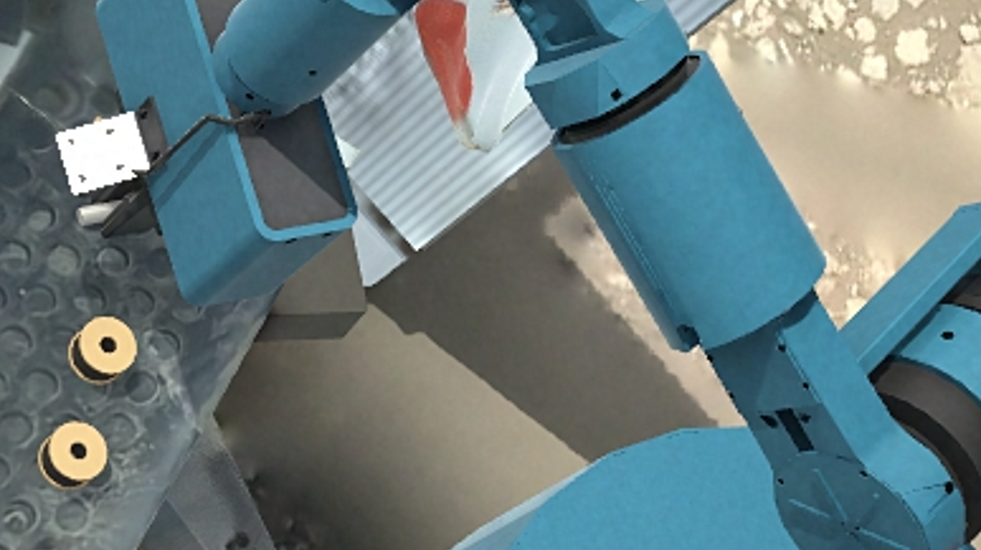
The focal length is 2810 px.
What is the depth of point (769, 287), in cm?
103.8
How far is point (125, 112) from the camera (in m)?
1.198
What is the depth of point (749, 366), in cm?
107.3
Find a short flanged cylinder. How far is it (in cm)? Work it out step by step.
Pixel: (115, 348)
Opposite edges: (78, 375), (126, 327)
Size in the image = √((126 - 78)² + (375 - 327)²) = 68 px
Physical size ≈ 3.0 cm
Distance = focal length × physical size / size in the image = 2810 × 3.0 / 68 = 124.0 cm
